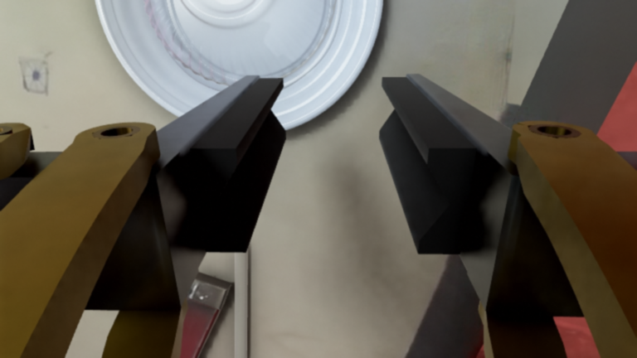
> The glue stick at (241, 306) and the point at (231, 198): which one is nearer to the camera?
the point at (231, 198)
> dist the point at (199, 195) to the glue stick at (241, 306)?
around 0.166 m
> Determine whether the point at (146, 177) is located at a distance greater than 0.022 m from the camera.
yes
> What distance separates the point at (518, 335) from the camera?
around 0.056 m
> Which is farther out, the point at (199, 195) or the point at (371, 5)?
the point at (371, 5)
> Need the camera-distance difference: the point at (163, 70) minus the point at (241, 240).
around 0.121 m
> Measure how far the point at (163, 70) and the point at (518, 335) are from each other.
around 0.187 m
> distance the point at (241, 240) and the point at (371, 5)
around 0.148 m
